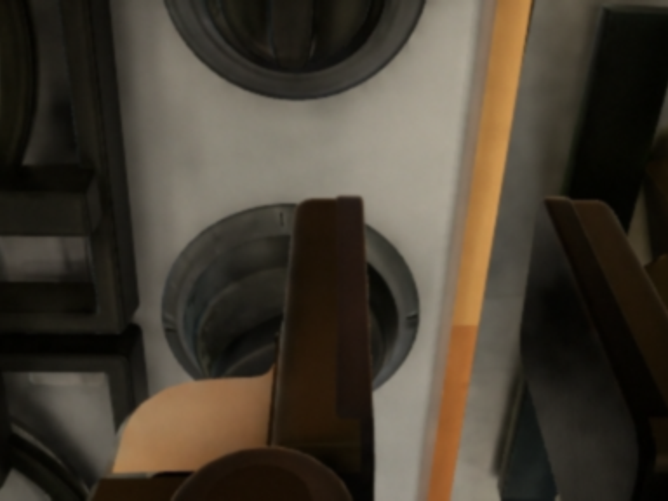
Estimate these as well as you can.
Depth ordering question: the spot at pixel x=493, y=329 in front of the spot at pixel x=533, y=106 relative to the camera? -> no
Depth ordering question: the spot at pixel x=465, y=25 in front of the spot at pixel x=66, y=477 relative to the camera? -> yes
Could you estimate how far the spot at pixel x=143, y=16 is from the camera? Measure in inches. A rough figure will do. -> By my estimate, the spot at pixel x=143, y=16 is 6 in from the camera.
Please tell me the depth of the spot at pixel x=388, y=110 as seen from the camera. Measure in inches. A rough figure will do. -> Relative to the camera, the spot at pixel x=388, y=110 sits at a depth of 7 in.
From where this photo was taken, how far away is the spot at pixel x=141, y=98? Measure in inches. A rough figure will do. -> The spot at pixel x=141, y=98 has a depth from the camera of 7 in.
